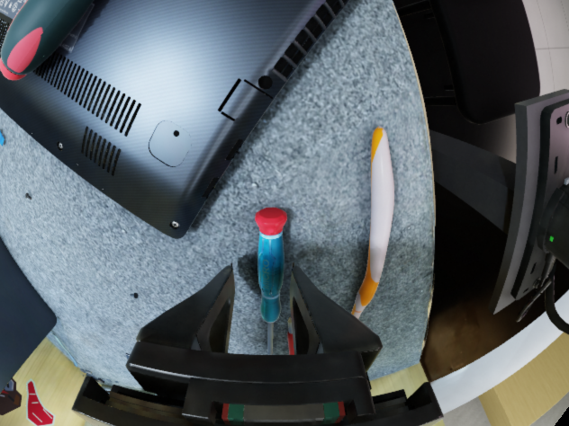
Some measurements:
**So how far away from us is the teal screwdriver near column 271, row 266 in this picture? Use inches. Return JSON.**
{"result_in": 5}

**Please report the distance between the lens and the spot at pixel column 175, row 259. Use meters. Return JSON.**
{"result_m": 0.15}

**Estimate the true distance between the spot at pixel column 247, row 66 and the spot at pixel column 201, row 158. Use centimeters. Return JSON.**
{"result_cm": 4}

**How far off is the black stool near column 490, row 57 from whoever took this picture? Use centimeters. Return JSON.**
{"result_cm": 33}

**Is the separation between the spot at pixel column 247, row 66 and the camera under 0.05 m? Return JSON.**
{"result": false}

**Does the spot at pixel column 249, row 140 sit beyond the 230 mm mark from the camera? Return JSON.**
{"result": false}

